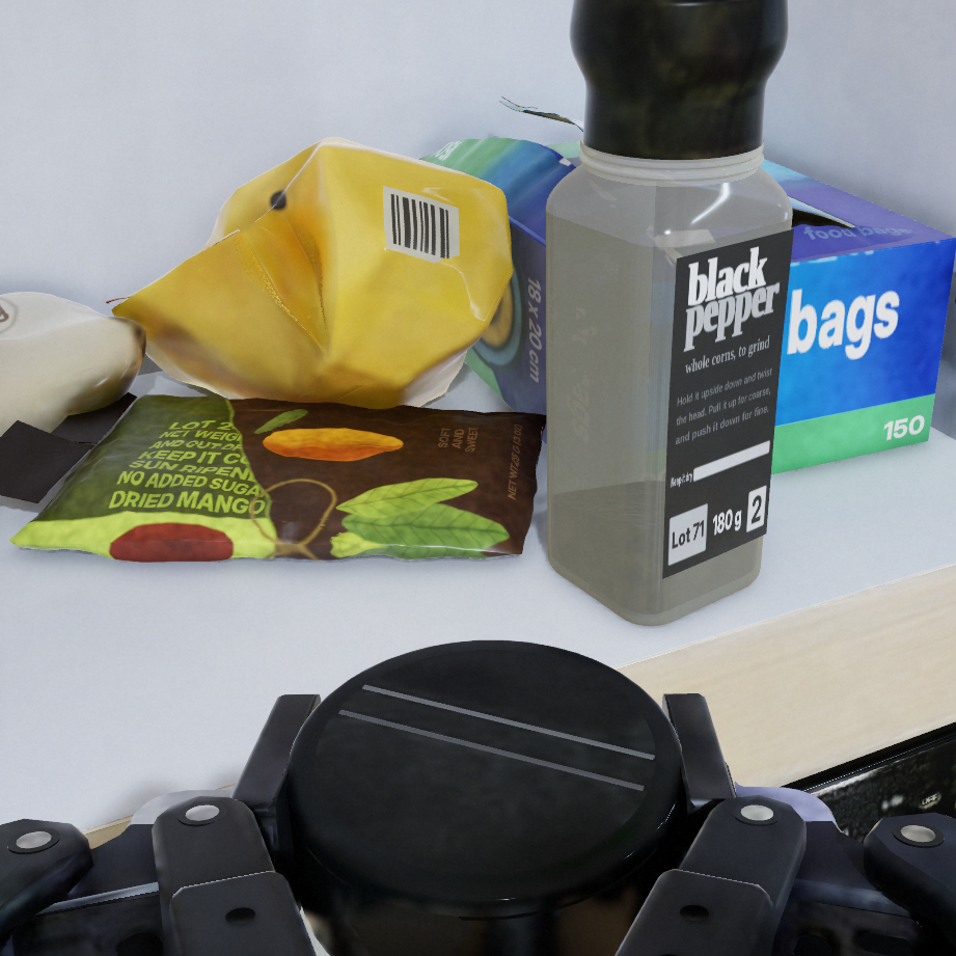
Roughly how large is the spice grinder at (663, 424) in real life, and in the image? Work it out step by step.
Actual size ≈ 13.1 cm
Endpoints: (658, 625), (671, 159)
Size in the image = √((671 - 658)² + (625 - 159)²) = 466 px
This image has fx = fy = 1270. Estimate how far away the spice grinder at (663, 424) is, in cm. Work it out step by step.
Distance = focal length · actual size / size in the image = 1270 · 13.1 / 466 = 35.7 cm
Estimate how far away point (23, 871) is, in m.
0.141
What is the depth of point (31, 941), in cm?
14.4
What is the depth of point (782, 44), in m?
0.311
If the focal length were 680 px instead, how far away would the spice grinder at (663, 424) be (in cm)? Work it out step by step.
Distance = focal length · actual size / size in the image = 680 · 13.1 / 466 = 19.1 cm
